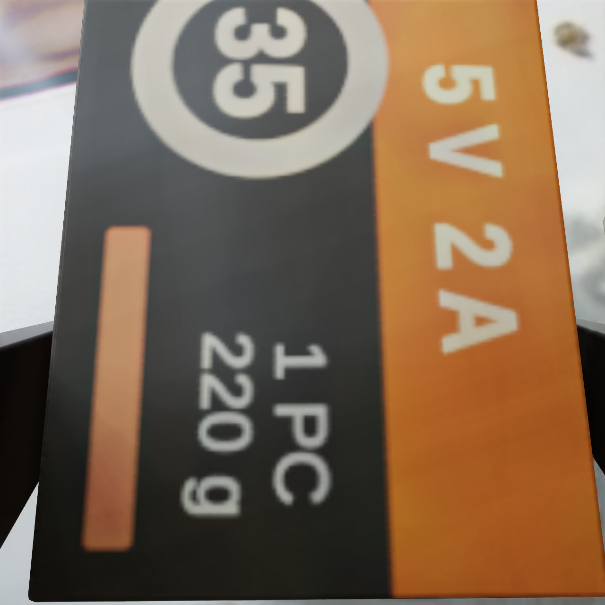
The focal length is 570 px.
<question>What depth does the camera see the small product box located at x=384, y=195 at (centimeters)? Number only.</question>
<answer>8.7</answer>
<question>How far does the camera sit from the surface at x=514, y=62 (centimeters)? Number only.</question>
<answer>9.2</answer>
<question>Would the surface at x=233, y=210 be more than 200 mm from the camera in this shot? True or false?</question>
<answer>false</answer>
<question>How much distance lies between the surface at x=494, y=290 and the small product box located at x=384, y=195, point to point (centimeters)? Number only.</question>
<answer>2.2</answer>
